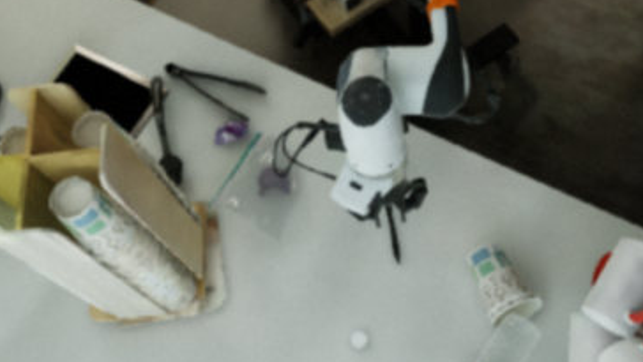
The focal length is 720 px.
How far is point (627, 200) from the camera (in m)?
2.142
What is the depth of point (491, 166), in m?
1.332
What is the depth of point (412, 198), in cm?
121.3
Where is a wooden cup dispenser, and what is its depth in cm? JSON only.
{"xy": [23, 223], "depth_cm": 92.6}
